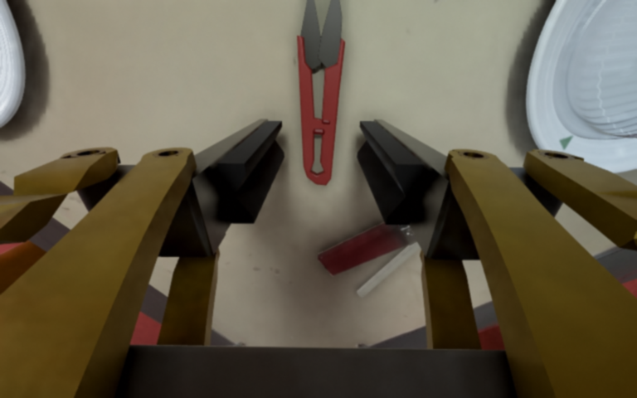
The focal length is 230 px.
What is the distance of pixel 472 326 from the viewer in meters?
0.044

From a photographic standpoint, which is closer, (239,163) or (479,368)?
(479,368)

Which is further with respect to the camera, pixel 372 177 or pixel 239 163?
pixel 372 177

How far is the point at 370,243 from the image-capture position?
0.165 meters

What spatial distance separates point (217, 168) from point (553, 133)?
0.582 ft

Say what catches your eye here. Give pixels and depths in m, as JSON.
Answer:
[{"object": "red handled snips", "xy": [316, 45], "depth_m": 0.118}, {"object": "glue stick", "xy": [414, 249], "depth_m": 0.173}, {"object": "red lighter", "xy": [333, 259], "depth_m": 0.172}]

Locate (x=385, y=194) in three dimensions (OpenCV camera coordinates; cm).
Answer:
(2.3, -0.2, 7.8)

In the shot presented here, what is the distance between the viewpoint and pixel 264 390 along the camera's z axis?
0.055 feet

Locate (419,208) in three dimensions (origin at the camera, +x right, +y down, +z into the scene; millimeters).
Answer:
(29, 3, 65)

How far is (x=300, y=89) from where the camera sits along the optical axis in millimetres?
126

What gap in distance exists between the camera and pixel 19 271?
11.32 inches

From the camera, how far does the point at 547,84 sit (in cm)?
12.1

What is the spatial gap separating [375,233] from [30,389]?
16.0 cm

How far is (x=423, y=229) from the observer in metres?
0.062

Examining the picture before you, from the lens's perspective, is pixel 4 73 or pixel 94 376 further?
pixel 4 73

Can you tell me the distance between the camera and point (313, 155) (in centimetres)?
14.3

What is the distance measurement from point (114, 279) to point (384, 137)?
88 millimetres

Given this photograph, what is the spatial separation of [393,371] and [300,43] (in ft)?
0.449
